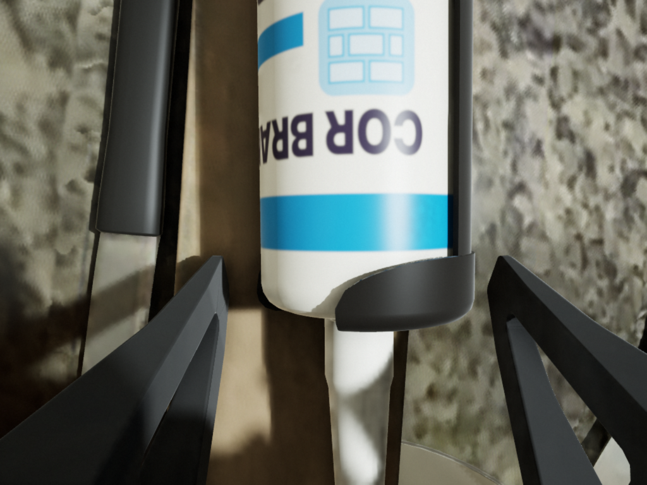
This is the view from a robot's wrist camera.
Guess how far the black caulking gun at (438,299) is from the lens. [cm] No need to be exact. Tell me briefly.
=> The camera sees the black caulking gun at (438,299) at a depth of 10 centimeters.
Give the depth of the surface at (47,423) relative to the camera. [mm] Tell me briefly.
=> From the lens, the surface at (47,423) is about 69 millimeters away.
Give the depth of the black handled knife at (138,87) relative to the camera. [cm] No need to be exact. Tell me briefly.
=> From the lens, the black handled knife at (138,87) is about 14 centimeters away.
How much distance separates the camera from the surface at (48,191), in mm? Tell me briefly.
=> From the lens, the surface at (48,191) is about 145 millimeters away.
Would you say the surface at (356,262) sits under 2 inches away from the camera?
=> no
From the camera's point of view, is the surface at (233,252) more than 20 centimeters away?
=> no
